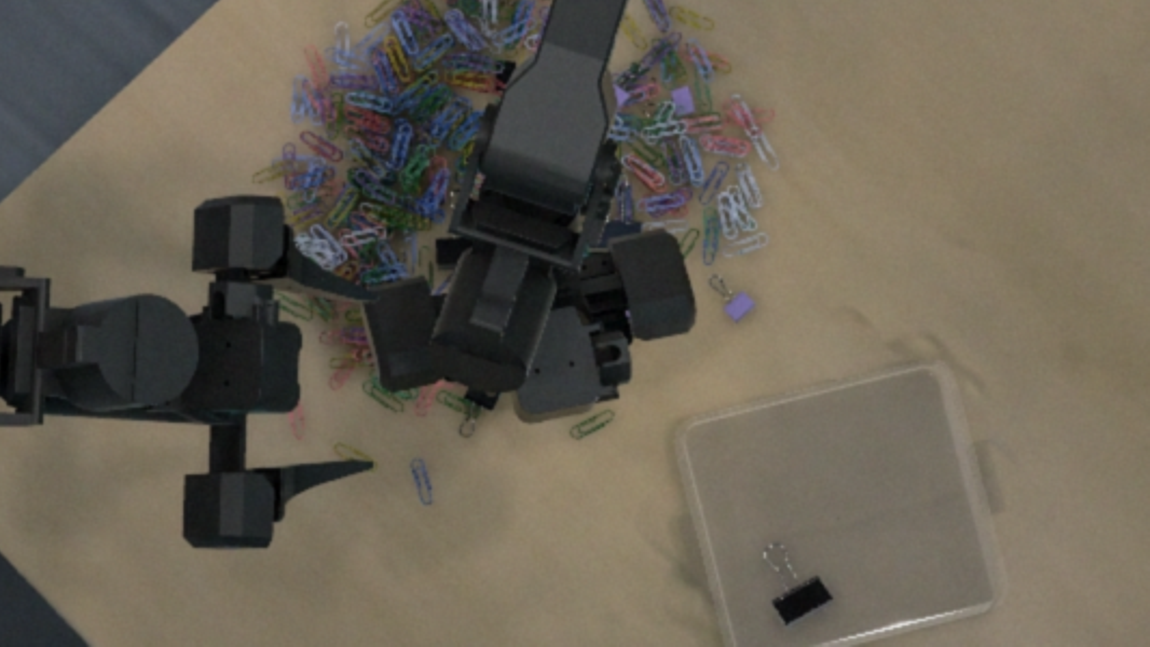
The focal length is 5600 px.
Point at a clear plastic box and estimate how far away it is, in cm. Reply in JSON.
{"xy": [738, 469], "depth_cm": 334.0}
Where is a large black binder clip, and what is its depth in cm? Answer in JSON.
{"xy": [795, 607], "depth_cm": 331.6}
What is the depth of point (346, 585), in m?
3.336
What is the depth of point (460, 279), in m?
3.094
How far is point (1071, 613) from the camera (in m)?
3.326
